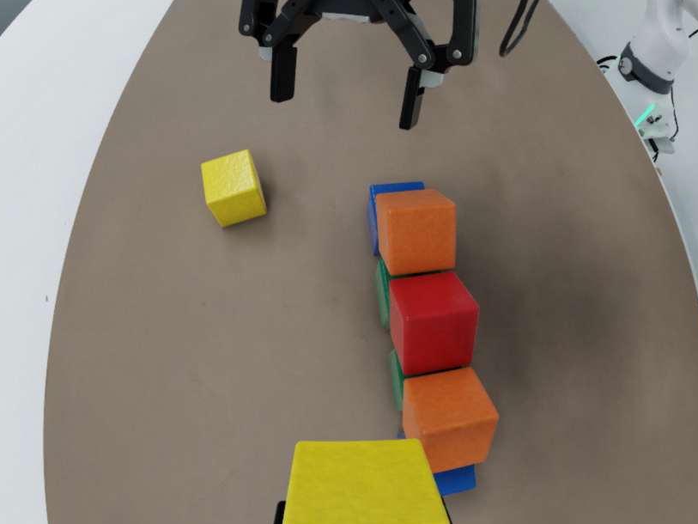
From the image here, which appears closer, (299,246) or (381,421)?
(381,421)

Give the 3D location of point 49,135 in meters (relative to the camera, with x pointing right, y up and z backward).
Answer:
(-0.473, 0.201, -0.409)

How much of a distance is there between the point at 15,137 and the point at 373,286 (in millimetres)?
657

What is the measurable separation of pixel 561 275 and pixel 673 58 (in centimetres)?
51.6

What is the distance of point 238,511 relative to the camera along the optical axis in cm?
24.9

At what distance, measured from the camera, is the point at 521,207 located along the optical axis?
1.178 feet

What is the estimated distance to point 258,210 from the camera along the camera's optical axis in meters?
0.340

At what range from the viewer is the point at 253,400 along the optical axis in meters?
0.287

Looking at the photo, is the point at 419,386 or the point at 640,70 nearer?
the point at 419,386

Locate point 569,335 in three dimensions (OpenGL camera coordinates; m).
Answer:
(0.219, -0.073, -0.308)

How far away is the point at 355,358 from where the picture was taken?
0.302 meters

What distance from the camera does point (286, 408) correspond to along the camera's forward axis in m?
0.285

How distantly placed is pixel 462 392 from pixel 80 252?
40.8 centimetres

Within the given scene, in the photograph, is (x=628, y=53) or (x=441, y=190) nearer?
(x=441, y=190)

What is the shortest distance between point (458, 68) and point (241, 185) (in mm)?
348

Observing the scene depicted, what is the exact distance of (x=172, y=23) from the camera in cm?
49.7

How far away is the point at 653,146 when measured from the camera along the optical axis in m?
0.546

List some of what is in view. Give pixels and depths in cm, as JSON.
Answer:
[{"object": "yellow block", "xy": [357, 486], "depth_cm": 10.1}, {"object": "red block", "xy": [443, 342], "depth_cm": 22.0}, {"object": "orange block", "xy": [405, 228], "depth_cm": 23.8}]
